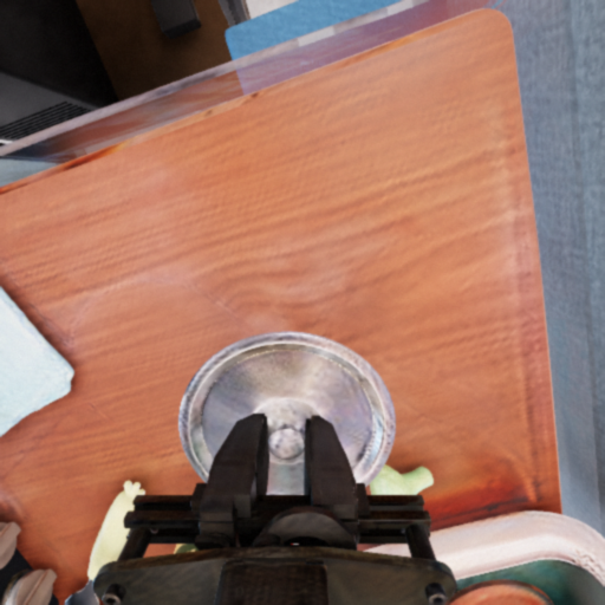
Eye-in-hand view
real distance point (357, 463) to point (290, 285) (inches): 4
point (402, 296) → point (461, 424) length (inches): 4
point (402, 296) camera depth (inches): 8
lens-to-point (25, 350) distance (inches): 8
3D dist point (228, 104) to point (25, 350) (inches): 7
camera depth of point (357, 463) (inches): 7
